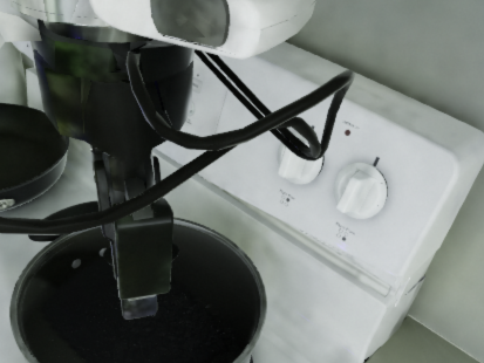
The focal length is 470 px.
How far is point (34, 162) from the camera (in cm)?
77.1
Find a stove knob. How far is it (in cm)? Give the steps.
Position in the image: (362, 179)
Endpoints: (360, 162), (360, 218)
Apparent size = 218 − 162 = 56 px
Physical size ≈ 5.3 cm
Depth = focal length × physical size ÷ apparent size = 470 × 5.3 ÷ 56 = 44.5 cm
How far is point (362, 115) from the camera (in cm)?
43.9
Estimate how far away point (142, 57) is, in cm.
20.1
